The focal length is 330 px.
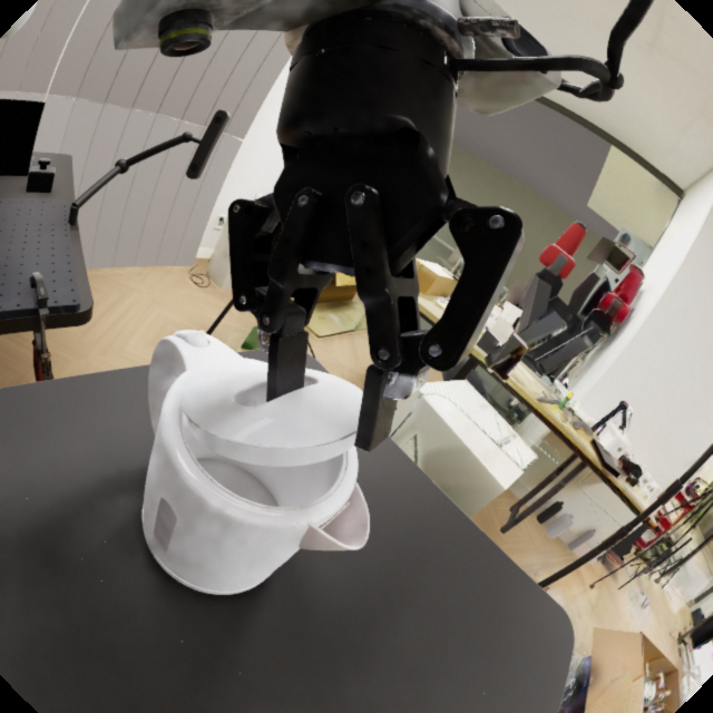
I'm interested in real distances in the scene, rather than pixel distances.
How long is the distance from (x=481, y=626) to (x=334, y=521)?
28.9 centimetres

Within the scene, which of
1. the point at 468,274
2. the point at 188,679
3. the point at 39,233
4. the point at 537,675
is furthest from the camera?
the point at 39,233

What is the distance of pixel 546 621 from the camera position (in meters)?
0.312

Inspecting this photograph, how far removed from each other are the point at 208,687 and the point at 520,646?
1.200 feet

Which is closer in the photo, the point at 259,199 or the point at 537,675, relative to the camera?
the point at 259,199

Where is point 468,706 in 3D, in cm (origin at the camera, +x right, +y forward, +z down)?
(11.4, 18.3, 35.7)

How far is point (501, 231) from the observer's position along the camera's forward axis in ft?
0.295

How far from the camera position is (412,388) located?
121mm

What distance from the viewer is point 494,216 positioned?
0.090 m

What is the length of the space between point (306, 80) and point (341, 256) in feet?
0.231

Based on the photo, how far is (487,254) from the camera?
0.094 meters

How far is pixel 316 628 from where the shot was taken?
0.218 m

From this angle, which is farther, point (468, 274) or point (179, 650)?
point (179, 650)

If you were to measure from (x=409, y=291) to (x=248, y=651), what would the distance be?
0.927 ft

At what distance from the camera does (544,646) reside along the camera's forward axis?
27.1 centimetres

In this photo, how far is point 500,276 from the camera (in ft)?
0.306

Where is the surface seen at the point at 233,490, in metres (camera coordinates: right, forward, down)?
(-0.114, 0.273, 0.124)
